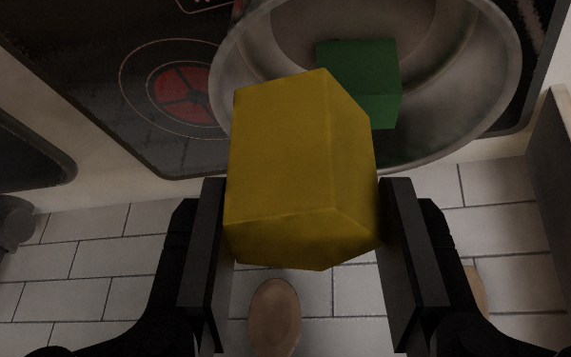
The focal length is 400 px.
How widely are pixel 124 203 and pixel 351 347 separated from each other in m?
0.252

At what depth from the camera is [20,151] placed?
369 mm

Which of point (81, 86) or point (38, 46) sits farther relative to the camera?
point (81, 86)

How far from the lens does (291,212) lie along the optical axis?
0.277ft

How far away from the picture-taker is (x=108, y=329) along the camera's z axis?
0.333 meters

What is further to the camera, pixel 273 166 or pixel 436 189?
pixel 436 189

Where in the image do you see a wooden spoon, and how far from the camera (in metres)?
[268,319], 0.266 metres

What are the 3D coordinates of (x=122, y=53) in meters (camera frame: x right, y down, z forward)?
(-0.087, -0.067, 0.216)

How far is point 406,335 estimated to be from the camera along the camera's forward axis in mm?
84

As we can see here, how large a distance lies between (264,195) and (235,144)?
0.018m

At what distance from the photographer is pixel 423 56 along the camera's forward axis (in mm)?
209

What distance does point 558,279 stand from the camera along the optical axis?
0.833ft

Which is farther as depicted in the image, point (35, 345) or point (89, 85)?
point (35, 345)

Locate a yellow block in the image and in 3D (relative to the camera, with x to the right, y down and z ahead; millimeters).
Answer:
(327, 188), at (9, 2, 84)

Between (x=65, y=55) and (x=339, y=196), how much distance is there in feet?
0.657

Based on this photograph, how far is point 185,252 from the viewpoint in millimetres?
89

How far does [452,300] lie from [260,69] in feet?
0.541

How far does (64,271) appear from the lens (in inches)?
14.80

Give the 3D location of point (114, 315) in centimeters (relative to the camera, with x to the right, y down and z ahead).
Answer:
(-14.3, 11.5, 33.8)
